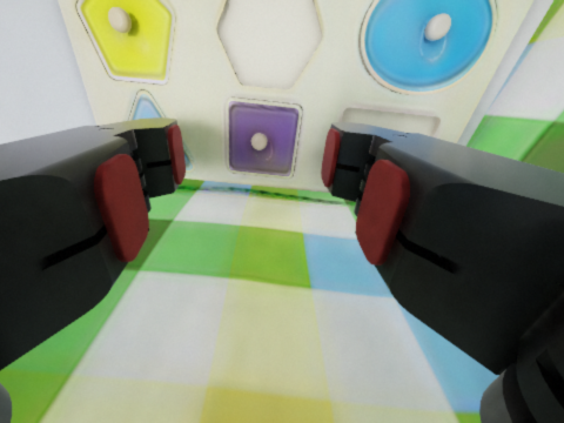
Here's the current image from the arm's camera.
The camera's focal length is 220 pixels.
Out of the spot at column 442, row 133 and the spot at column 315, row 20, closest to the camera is the spot at column 315, row 20.
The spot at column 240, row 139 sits 18.2 cm from the camera.
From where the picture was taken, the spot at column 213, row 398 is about 8.2 cm away.
